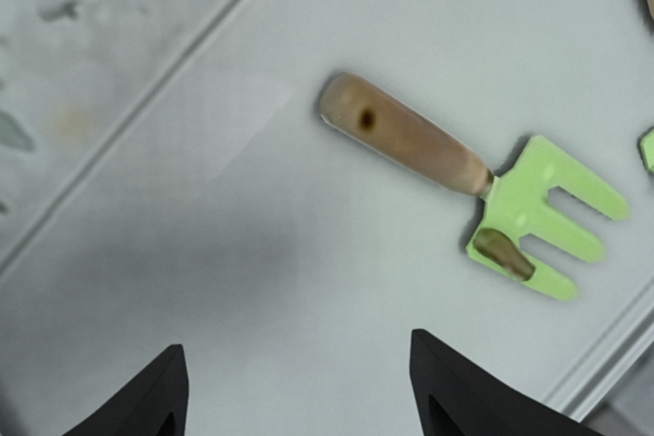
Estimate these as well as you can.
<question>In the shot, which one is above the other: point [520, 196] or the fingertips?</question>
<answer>point [520, 196]</answer>
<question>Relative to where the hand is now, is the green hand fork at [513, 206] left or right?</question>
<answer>right</answer>
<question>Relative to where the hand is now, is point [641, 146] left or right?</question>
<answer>right</answer>
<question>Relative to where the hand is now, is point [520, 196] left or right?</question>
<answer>right</answer>
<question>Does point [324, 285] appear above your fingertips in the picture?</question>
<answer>yes</answer>
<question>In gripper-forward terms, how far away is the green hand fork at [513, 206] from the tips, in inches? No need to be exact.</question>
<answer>4 in</answer>
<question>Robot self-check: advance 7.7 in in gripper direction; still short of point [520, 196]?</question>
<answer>no</answer>
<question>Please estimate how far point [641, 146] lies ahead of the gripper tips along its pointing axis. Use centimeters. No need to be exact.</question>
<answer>13 cm</answer>
